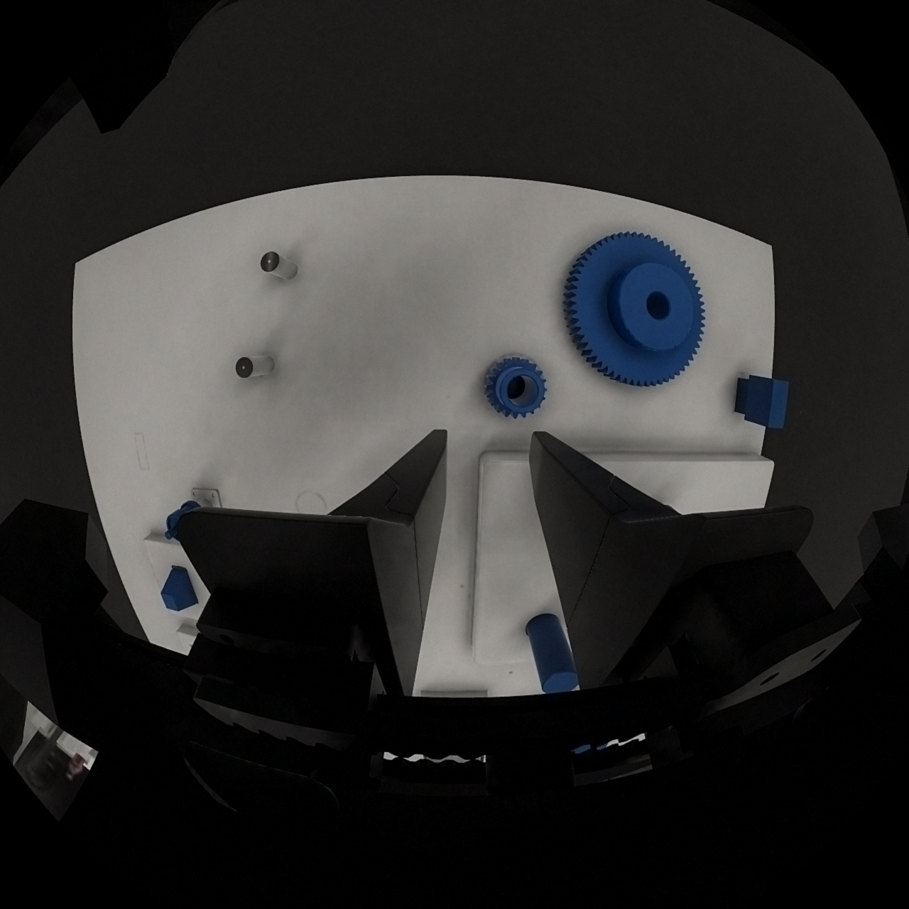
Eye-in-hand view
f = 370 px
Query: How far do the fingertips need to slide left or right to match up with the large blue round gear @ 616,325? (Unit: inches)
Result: 1.9 in to the right
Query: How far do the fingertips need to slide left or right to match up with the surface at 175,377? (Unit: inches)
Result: 5.5 in to the left
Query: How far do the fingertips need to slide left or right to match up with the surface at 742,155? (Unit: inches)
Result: 5.8 in to the right
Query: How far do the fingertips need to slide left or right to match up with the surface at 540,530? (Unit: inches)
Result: 0.9 in to the right
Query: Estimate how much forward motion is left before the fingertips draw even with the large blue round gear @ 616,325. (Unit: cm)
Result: 3.2 cm
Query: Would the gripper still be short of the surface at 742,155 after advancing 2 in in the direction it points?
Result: yes
